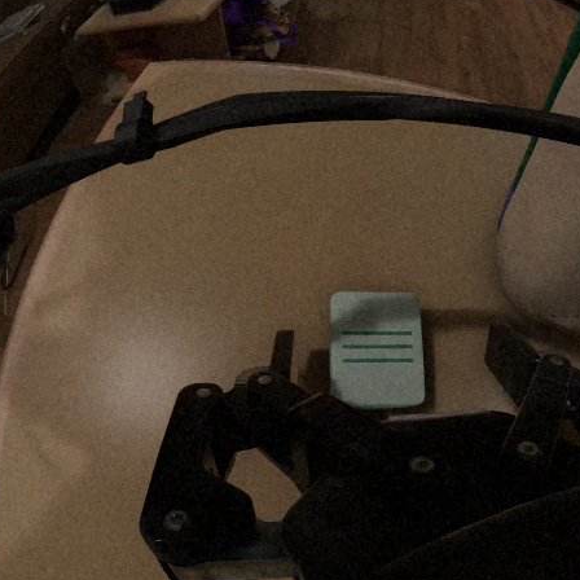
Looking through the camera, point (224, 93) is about 0.245m away.
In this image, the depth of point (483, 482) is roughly 0.066m.
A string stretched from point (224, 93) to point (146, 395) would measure 0.205m.
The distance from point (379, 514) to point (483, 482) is 0.025m.
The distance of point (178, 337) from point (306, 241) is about 0.082m.
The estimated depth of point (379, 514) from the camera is 0.063m.
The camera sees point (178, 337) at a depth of 0.184m.
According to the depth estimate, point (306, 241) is 0.197m from the camera.
